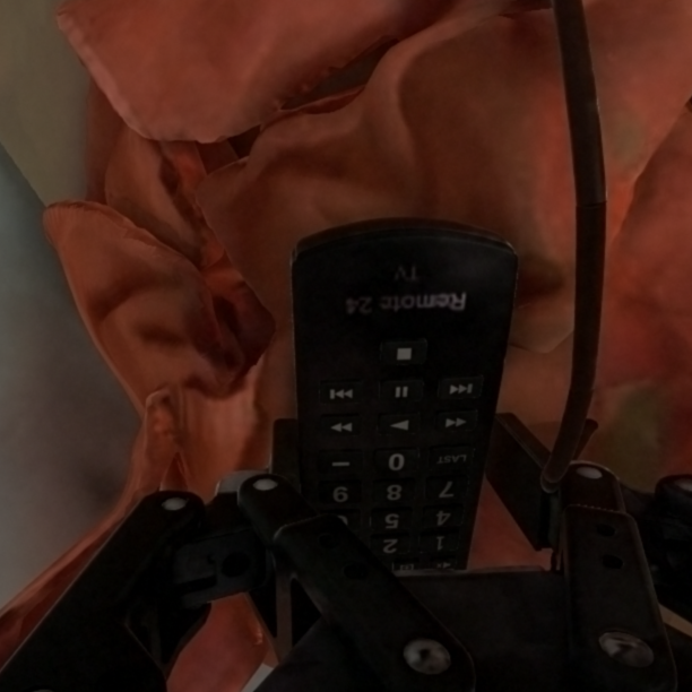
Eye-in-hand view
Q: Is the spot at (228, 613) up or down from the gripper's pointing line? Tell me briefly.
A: Move down.
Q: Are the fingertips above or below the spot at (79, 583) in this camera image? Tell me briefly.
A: The fingertips appear above the spot at (79, 583) in the camera image.
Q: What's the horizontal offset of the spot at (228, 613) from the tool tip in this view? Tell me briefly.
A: From here, 54 millimeters to the left.
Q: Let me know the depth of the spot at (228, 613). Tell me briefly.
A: 210 millimeters or so.
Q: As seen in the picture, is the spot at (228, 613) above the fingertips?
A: No.
